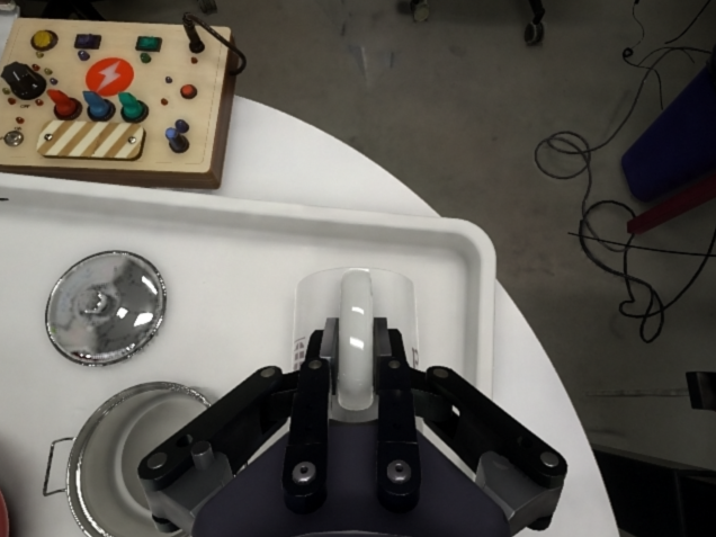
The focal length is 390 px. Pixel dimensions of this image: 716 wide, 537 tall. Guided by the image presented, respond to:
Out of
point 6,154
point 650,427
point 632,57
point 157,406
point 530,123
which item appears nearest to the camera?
point 157,406

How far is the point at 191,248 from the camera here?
0.323m

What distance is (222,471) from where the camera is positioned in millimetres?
117

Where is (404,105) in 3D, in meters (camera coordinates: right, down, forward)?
(0.148, -0.518, 1.262)

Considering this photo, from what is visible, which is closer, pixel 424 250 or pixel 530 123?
pixel 424 250

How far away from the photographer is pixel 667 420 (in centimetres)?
97.7

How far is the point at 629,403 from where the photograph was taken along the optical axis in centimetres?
98.9

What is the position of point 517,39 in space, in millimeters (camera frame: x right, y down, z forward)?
(540, -773, 1347)

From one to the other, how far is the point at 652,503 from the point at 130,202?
1.831 feet

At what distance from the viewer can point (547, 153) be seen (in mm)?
1214

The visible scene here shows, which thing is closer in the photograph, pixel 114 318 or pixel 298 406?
pixel 298 406

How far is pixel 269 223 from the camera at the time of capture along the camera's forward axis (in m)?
0.313

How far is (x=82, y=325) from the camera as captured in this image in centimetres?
29.1

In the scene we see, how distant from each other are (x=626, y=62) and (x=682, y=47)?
8.17 inches

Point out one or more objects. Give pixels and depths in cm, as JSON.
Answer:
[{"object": "silver lid", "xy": [122, 322], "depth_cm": 29.3}]

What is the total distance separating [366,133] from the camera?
1.229 m

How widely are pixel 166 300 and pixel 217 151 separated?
0.131 meters

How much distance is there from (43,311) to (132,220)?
9.7cm
